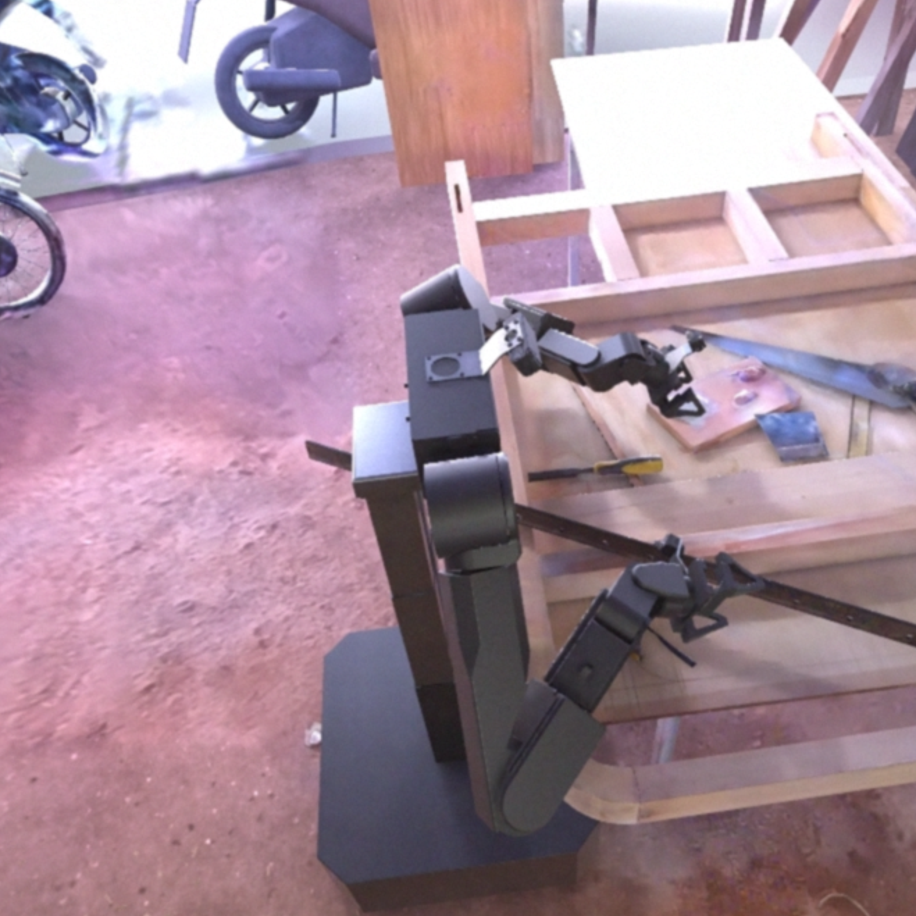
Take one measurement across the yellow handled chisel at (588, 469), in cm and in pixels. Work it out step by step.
True size ≈ 25.4 cm
Endpoints: (528, 474), (662, 463)
Size in pixels = sqrt((662 - 528)^2 + (474 - 463)^2) = 134 px
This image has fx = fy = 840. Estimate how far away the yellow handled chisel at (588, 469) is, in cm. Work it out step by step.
Depth = focal length * true size / size in pixels = 840 * 25.4 / 134 = 159.2 cm
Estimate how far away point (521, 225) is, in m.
2.120
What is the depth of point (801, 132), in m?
2.453
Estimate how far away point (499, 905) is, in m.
1.895
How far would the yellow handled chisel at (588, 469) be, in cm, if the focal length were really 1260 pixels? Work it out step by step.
Depth = focal length * true size / size in pixels = 1260 * 25.4 / 134 = 238.8 cm
